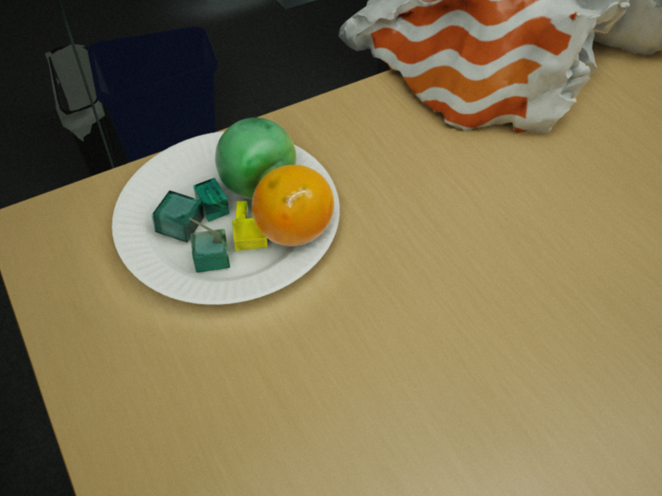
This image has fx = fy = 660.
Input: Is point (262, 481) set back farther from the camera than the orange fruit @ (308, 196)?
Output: no
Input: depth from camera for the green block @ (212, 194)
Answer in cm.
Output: 66.7 cm
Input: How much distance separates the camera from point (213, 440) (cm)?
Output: 54.2 cm
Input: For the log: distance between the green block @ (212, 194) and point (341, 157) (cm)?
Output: 16.2 cm
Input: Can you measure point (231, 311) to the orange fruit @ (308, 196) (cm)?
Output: 13.0 cm
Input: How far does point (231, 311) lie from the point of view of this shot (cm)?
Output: 61.7 cm
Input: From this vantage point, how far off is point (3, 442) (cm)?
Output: 153.6 cm
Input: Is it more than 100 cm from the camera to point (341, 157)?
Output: no
